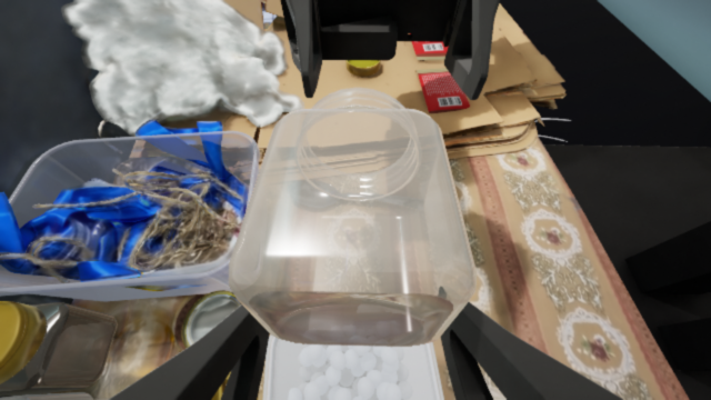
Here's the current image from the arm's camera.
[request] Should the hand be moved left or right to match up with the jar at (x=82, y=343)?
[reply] left
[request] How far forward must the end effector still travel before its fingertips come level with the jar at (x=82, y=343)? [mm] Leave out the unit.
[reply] 92
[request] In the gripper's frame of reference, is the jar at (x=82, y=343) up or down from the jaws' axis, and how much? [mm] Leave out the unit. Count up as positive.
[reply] -136
